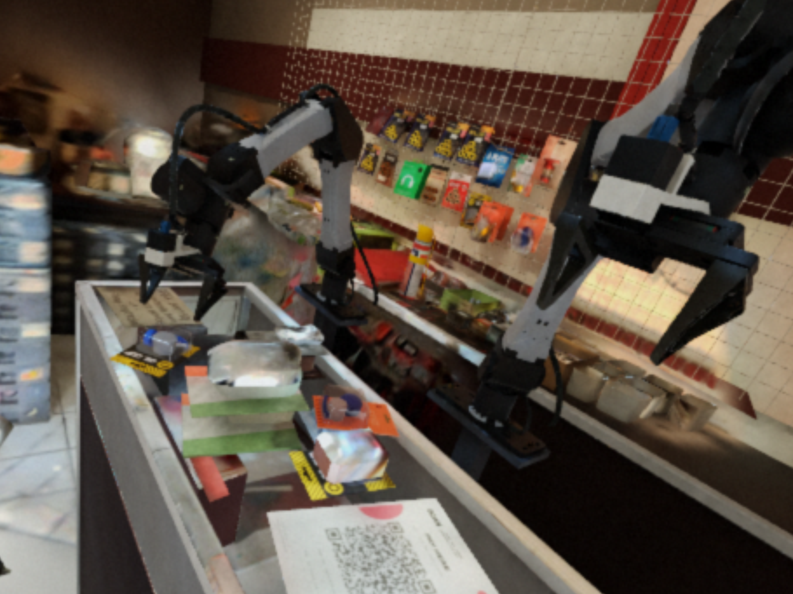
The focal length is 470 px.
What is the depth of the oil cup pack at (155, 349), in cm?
77.1
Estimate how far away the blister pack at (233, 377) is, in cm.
62.5
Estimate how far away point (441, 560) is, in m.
0.521
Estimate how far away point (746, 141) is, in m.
0.321
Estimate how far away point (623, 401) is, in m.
1.129
